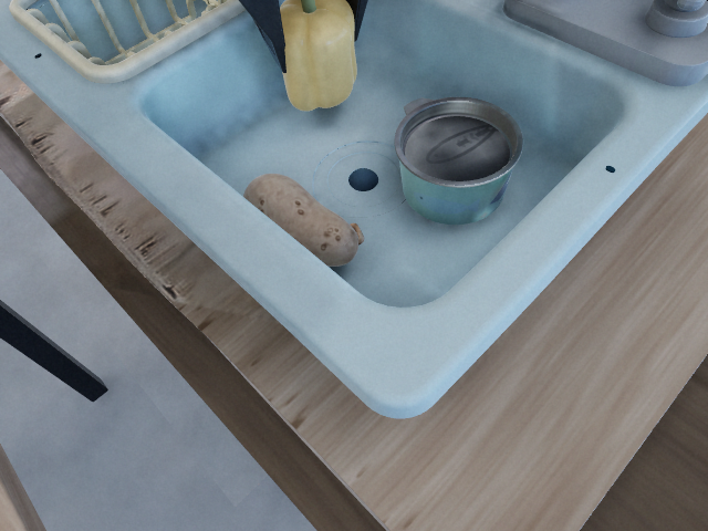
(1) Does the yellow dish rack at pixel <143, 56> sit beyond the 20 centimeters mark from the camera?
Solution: Yes.
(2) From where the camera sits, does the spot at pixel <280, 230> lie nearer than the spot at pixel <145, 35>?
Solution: Yes.
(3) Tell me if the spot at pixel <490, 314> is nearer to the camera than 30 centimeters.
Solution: Yes.
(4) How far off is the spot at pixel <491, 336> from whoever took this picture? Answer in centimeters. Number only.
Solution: 19.4
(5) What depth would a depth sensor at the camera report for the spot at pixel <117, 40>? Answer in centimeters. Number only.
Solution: 39.0
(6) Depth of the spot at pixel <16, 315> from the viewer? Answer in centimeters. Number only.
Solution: 81.2
